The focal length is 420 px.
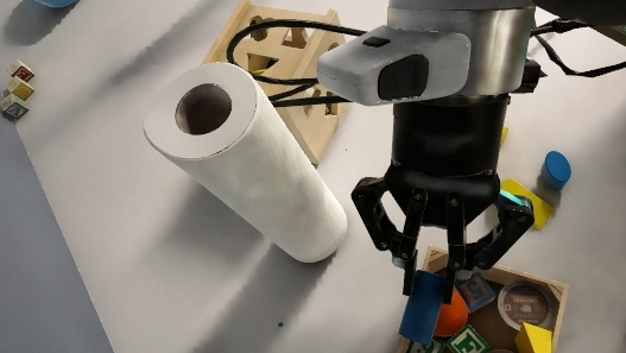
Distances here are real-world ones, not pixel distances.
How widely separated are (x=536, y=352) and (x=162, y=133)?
361mm

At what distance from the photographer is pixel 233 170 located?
1.003 ft

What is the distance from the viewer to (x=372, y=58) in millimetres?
235

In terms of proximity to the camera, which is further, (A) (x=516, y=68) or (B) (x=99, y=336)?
(B) (x=99, y=336)

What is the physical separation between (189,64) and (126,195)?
25.4cm

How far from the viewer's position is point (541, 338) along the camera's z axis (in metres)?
0.368

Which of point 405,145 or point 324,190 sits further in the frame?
point 324,190

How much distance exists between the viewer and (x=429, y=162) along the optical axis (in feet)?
0.907

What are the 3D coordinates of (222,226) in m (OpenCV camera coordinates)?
(-0.127, 0.072, 0.590)

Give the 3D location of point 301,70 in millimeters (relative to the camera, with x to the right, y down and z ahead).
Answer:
(-13, -118, 481)

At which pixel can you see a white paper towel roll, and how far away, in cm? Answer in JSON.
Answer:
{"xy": [265, 178], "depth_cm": 33.2}

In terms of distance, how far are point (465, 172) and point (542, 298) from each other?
207mm

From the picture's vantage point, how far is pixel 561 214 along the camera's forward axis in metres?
0.469

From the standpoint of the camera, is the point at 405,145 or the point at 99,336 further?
the point at 99,336

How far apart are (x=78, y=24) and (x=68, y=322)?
655mm

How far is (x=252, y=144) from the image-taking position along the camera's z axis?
297 millimetres

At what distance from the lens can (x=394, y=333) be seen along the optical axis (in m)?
0.464

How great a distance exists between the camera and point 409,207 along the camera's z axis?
317mm
